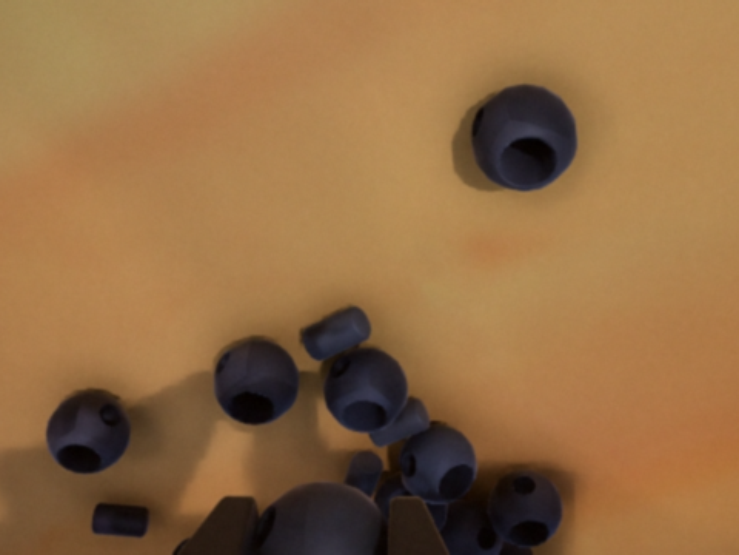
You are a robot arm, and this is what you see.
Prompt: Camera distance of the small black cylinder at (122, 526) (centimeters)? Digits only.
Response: 23.9

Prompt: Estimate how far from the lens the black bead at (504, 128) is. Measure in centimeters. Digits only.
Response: 15.0

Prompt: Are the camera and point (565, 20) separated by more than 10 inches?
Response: no

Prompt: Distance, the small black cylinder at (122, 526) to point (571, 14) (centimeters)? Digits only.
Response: 16.6

